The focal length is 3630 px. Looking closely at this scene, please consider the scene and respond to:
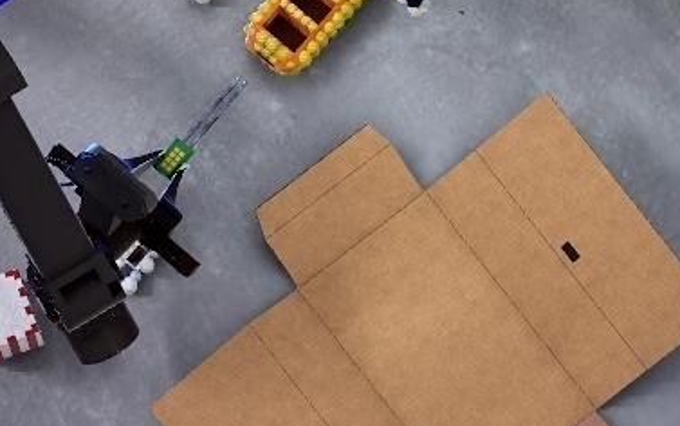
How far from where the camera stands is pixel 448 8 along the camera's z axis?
348.2 cm

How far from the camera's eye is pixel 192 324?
3428 millimetres

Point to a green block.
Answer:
(179, 156)

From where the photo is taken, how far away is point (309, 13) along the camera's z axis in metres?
3.457

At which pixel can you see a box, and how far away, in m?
(345, 379), 3.415 m

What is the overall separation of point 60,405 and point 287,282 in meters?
0.243

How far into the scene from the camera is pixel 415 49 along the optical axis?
3.475 m

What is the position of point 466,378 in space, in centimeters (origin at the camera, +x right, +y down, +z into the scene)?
(11.9, 15.6, 343.1)

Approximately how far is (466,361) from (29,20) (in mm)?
526

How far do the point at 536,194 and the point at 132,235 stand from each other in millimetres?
392

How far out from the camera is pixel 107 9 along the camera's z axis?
3.465m

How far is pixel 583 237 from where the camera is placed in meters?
3.410

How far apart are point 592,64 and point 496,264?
0.711 ft

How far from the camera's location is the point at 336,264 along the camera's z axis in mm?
3440

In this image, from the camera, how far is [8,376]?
11.193 ft

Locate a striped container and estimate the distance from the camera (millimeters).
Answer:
[9, 329], 3317 millimeters

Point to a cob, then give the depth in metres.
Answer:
(296, 38), 3.453 metres

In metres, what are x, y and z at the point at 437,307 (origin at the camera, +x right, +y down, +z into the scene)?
(0.092, 0.090, 3.439)
